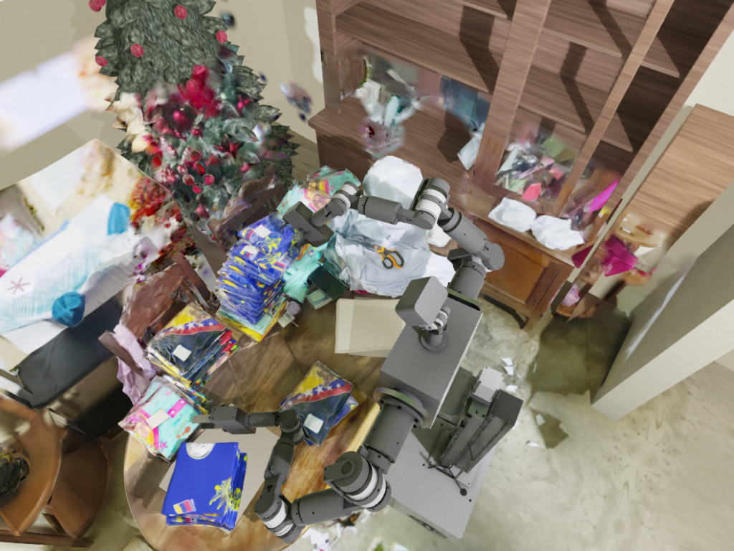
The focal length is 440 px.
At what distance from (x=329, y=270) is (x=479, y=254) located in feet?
2.239

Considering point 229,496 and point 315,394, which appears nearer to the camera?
point 229,496

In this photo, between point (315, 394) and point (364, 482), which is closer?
point (364, 482)

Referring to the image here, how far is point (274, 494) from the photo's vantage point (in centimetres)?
116.5

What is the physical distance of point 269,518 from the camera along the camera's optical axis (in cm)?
114.4

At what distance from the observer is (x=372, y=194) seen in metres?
1.794

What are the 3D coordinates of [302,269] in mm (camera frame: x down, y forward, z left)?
(-23, 1689, 250)

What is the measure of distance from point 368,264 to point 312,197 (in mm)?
335

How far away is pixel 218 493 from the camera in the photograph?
1.239m

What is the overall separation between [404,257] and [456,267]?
1.129 feet

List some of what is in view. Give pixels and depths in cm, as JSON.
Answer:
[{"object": "dark pack", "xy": [177, 349], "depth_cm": 146.2}, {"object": "white rag", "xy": [512, 208], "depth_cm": 205.6}, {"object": "folded blue fabric", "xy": [189, 483], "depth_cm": 125.5}, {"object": "folded turquoise textile pack", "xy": [167, 407], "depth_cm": 142.3}]

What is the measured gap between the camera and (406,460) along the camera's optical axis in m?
1.861

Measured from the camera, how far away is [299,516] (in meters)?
1.128

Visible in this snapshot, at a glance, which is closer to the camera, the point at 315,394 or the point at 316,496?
the point at 316,496

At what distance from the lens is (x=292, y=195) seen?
1694 mm

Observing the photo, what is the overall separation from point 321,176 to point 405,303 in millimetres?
895

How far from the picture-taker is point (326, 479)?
3.354ft

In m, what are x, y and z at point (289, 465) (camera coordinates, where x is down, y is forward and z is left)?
(0.545, 1.256, 0.223)
